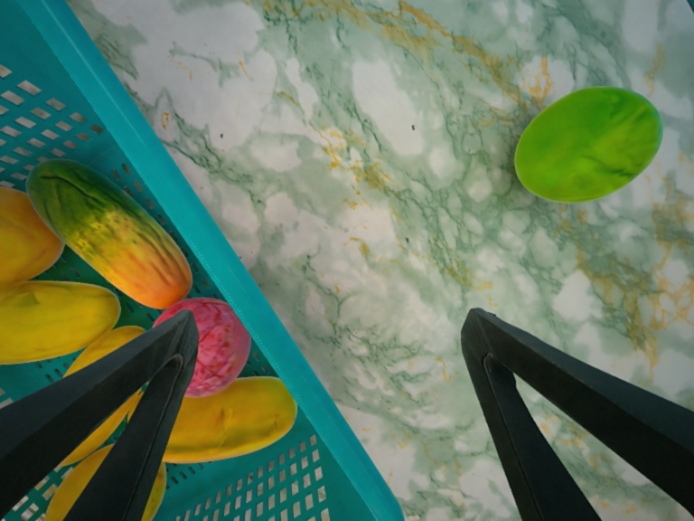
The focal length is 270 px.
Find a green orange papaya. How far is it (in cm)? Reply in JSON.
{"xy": [72, 203], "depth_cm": 16.3}
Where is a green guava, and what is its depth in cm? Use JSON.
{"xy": [578, 168], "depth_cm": 17.3}
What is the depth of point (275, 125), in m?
0.21
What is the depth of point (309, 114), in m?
0.21
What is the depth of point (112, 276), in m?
0.17
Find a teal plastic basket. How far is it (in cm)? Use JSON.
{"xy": [43, 46], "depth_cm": 13.1}
